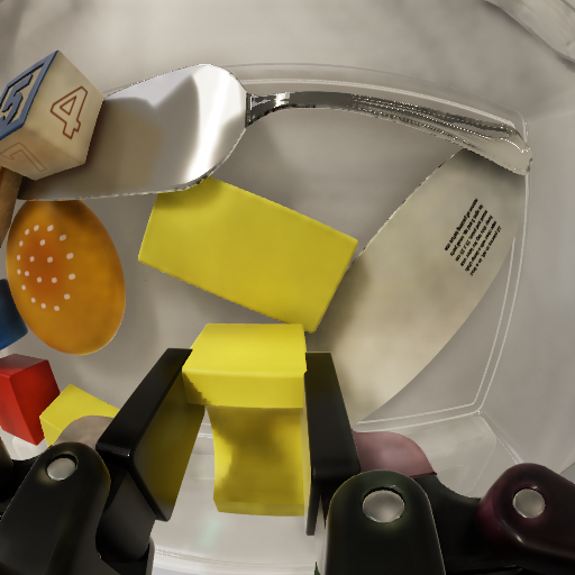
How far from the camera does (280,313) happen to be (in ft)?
0.273

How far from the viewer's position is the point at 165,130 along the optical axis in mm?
69

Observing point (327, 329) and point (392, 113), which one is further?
point (327, 329)

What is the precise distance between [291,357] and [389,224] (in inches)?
2.16

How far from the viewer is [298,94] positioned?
6.5 cm

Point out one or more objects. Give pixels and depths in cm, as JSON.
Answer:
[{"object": "yellow block", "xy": [231, 386], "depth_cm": 5.7}, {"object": "cake server", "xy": [126, 153], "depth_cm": 7.0}, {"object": "toy bun", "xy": [78, 261], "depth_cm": 7.7}]

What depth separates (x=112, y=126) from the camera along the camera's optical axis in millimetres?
70

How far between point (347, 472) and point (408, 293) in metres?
0.075

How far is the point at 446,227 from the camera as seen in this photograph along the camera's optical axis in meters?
0.087

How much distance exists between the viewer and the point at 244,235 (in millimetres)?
77

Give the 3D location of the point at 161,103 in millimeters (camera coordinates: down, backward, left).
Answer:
(-58, -70, 40)

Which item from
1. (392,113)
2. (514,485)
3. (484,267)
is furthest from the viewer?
(484,267)

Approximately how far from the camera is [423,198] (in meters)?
0.085

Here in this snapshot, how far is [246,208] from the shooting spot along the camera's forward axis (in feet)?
0.245

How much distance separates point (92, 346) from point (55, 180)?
0.211 ft

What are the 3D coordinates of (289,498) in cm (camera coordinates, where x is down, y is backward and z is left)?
(6.5, -7.1, -0.1)

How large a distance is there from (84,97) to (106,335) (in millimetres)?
86

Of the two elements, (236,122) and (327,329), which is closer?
(236,122)
